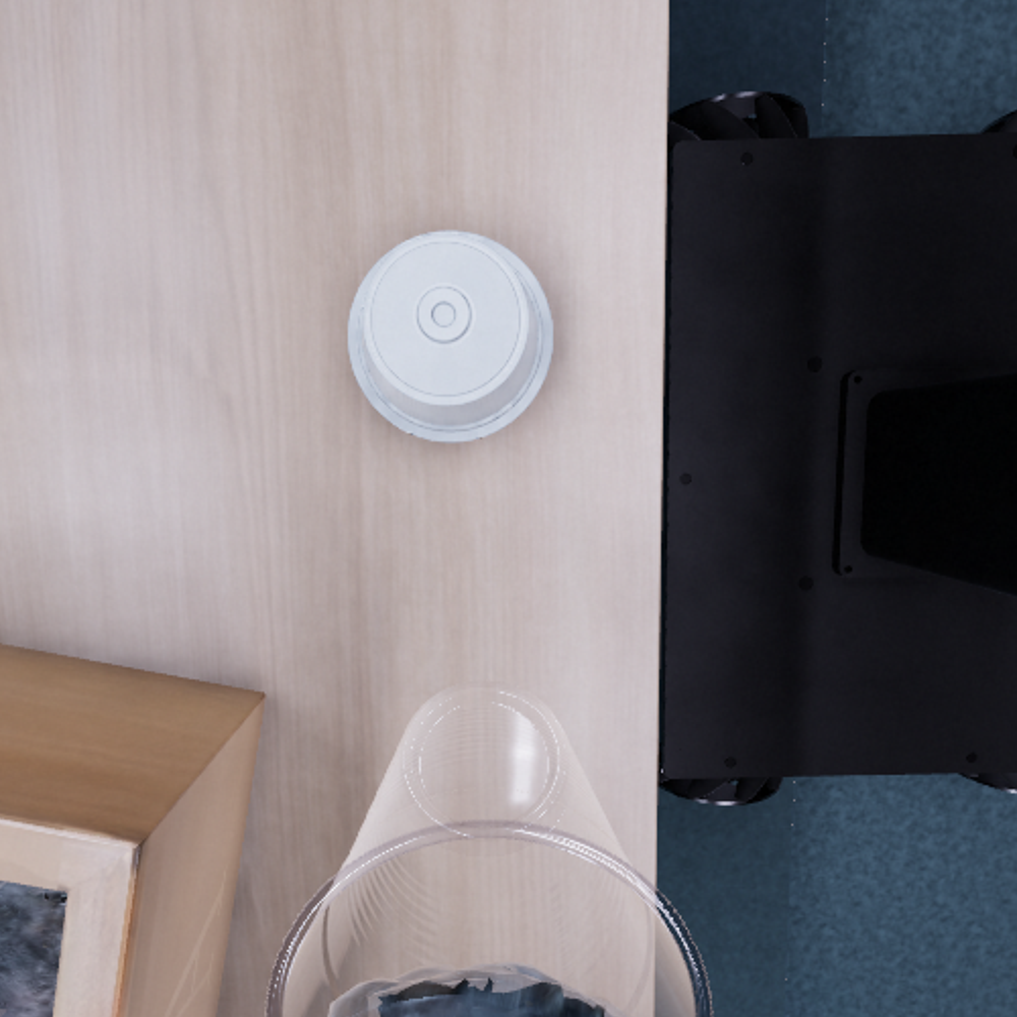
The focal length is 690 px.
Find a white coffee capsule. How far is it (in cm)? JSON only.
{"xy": [432, 322], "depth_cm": 14.7}
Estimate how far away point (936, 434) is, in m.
0.483
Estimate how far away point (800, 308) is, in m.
0.570
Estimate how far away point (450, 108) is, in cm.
17.6
